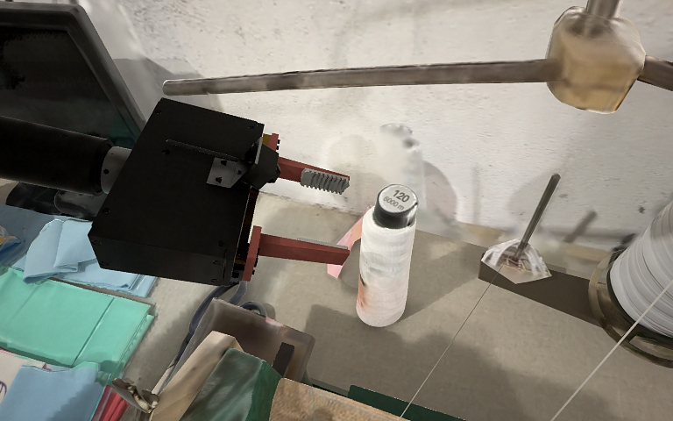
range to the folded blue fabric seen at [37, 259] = 18.9 inches
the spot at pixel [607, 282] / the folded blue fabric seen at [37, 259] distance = 26.8 inches
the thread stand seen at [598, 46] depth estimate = 4.2 inches
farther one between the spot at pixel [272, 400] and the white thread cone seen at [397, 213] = The white thread cone seen at [397, 213]
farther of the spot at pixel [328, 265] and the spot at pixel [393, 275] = The spot at pixel [328, 265]
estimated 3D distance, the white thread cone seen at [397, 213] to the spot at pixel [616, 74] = 7.6 inches
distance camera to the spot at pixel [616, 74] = 4.2 inches
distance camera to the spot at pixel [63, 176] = 10.0 inches
